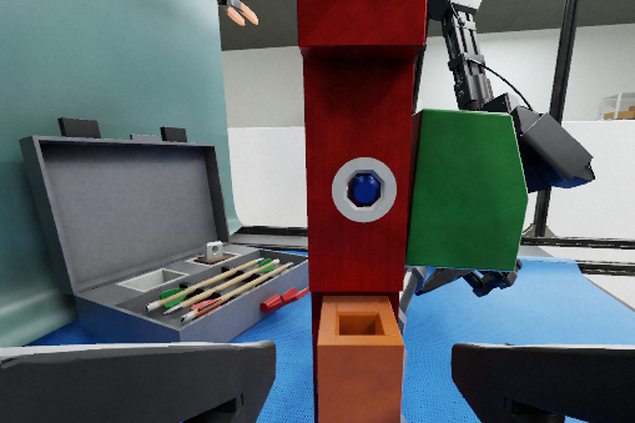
To be in line with the green-fletched arrow @ (266, 265), the fingertips should slide 4.5 in left.
The forward distance from the fingertips along the tool axis to the point at (497, 321) is 11.1 in.
Relative to my fingers, the red arrow @ (195, 311) is on my left.
The z-distance from the camera to the red arrow @ (195, 311) is 12.7 in.
The distance between the lens and the green-fletched arrow @ (266, 265) is 18.2 in.
In the end effector's own frame, reaching the point at (281, 383) takes a move of 2.3 in left, 4.1 in down and 7.0 in forward.
